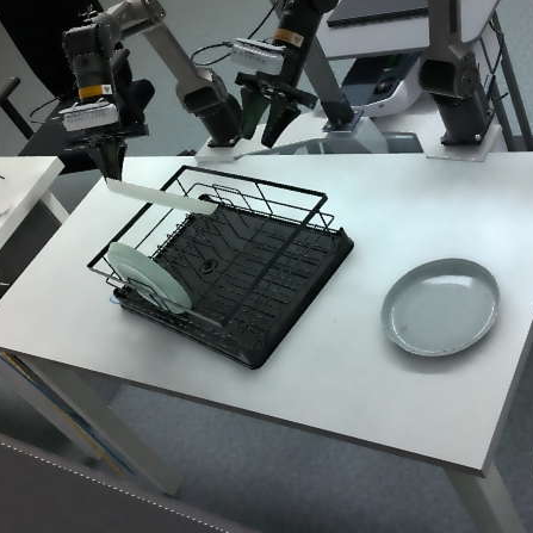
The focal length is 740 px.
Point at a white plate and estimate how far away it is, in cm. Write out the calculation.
Location: (159, 199)
Edge pixels: (107, 185), (214, 210)
Apparent size = sqrt((214 - 107)**2 + (210 - 185)**2) = 110 px
Real size ~ 17.2 cm
Distance from the camera = focal length * real size / apparent size = 740 * 17.2 / 110 = 115.7 cm
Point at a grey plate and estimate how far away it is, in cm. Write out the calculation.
Location: (452, 311)
Edge pixels: (386, 334), (495, 280)
Apparent size = sqrt((495 - 386)**2 + (334 - 280)**2) = 122 px
Real size ~ 18.4 cm
Distance from the camera = focal length * real size / apparent size = 740 * 18.4 / 122 = 111.6 cm
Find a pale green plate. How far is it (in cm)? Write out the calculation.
Location: (134, 259)
Edge pixels: (107, 251), (190, 301)
Apparent size = sqrt((190 - 107)**2 + (301 - 251)**2) = 97 px
Real size ~ 17.1 cm
Distance from the camera = focal length * real size / apparent size = 740 * 17.1 / 97 = 130.5 cm
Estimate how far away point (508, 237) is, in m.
1.19
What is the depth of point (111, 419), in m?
1.87
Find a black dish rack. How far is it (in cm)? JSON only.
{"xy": [290, 241], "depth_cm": 121.4}
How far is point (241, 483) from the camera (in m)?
2.00
